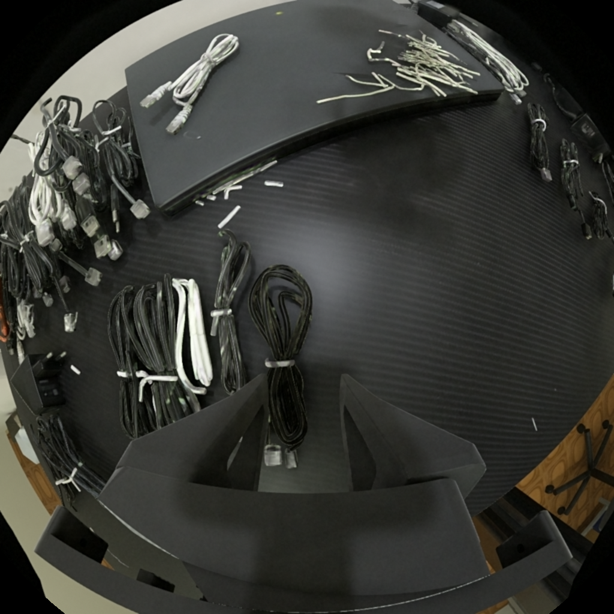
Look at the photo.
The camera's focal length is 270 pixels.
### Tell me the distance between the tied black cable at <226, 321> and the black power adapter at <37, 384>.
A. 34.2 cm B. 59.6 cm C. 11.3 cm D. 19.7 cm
D

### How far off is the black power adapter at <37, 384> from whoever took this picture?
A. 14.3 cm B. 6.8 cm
A

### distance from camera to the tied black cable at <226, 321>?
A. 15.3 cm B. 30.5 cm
A

